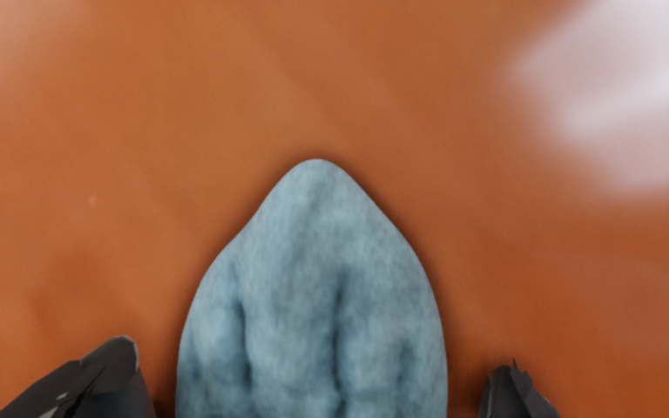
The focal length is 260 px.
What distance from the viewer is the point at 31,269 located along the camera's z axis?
3.79 inches

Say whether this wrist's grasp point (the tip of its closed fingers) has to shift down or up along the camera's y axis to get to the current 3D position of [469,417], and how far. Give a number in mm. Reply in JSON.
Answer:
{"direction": "down", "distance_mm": 18}

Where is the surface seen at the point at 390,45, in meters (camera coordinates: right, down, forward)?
(0.021, -0.060, 0.097)

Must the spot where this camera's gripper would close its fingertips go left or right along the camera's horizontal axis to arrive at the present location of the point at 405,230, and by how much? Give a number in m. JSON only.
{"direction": "right", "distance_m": 0.030}

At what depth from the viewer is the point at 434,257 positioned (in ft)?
0.308

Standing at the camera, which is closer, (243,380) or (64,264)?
(243,380)

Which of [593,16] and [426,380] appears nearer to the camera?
[426,380]

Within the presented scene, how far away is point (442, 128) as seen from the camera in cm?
9.6

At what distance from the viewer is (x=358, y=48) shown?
9.7cm

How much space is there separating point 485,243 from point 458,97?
5.4 cm

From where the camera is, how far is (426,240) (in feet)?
0.309

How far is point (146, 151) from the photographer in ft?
0.319

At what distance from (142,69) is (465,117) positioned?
0.121m

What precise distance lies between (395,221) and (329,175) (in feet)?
0.099

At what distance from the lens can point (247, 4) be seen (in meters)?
0.099

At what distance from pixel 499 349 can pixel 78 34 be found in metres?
0.192

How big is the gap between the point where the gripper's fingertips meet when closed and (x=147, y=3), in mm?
147

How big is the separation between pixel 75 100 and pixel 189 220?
0.063 m

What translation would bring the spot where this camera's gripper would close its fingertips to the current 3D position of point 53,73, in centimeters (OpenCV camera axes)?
(-10.0, -10.5, 0.0)

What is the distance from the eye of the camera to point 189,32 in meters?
0.099

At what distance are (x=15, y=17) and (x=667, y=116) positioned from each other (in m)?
0.243

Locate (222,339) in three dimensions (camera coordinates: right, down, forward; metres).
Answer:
(-0.030, 0.035, 0.072)

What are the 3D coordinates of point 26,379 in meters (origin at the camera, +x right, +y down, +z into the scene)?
(-0.111, 0.061, 0.095)

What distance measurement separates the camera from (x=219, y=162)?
97 millimetres
